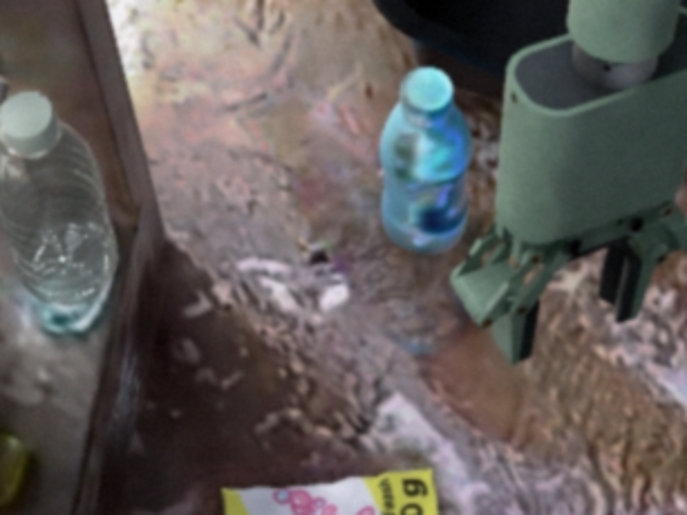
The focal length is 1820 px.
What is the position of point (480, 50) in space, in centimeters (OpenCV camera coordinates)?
(8.9, -13.5, 119.3)

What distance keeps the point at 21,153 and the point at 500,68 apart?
14.72 inches

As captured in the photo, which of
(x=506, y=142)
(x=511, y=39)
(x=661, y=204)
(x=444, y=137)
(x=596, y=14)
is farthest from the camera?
(x=511, y=39)

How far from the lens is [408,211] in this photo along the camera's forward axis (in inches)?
46.02

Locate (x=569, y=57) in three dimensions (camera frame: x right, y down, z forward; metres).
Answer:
(0.101, -0.089, 0.810)

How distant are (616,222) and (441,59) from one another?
0.365 metres

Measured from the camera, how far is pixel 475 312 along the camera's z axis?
0.899m

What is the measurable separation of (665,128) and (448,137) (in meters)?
0.287

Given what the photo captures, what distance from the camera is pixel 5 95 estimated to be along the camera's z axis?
1002 mm

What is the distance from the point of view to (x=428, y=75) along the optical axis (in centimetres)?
108.3

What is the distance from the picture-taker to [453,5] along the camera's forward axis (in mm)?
1300

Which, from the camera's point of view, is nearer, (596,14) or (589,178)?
(596,14)

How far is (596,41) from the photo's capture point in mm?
774

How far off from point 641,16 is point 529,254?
154 millimetres

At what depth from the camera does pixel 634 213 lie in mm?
886

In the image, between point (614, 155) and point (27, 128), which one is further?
point (27, 128)

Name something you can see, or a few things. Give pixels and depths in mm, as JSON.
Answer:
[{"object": "clear water bottle", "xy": [27, 204], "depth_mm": 969}, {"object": "blue plastic bottle", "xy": [410, 164], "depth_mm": 1116}]

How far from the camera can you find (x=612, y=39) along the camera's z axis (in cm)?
76.9
